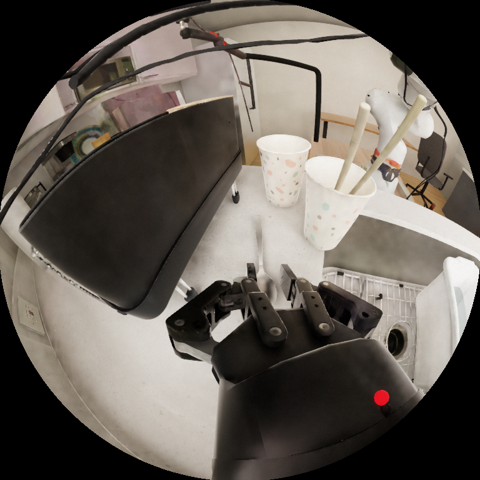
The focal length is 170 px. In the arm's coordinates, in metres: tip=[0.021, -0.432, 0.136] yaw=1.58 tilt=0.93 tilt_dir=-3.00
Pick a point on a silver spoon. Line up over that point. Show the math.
Silver spoon: at (267, 282)
Spot straight below the gripper: (265, 286)
Gap right in the image ≈ 0.002 m
Gap up in the image ≈ 0.005 m
Image right, in the arm's axes = (cos(yaw), sin(yaw)) = (cos(1.58), sin(1.58)) = (-0.009, 1.000)
Image up, in the arm's axes = (-sin(yaw), cos(yaw)) = (-1.000, -0.009)
Move = gap right × image right + gap up × image up = 0.002 × (-0.009, 1.000) + 0.005 × (-1.000, -0.009) = (-0.005, 0.002) m
Goal = tip + move = (0.021, -0.432) + (-0.005, 0.002) = (0.016, -0.430) m
Length of the move = √((-0.005)² + 0.002²) = 0.005 m
Lined up before moving (within 0.02 m)? 0.005 < 0.02, so yes
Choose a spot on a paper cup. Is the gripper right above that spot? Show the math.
Paper cup: at (282, 150)
Spot straight below the gripper: (265, 286)
Gap right in the image ≈ 0.053 m
Gap up in the image ≈ 0.214 m
Image right, in the arm's axes = (cos(yaw), sin(yaw)) = (cos(1.58), sin(1.58)) = (-0.009, 1.000)
Image up, in the arm's axes = (-sin(yaw), cos(yaw)) = (-1.000, -0.009)
Move = gap right × image right + gap up × image up = 0.053 × (-0.009, 1.000) + 0.214 × (-1.000, -0.009) = (-0.214, 0.051) m
Goal = tip + move = (0.021, -0.432) + (-0.214, 0.051) = (-0.193, -0.381) m
Length of the move = √((-0.214)² + 0.051²) = 0.220 m
Lined up (within 0.02 m)? 0.220 ≥ 0.02, so no
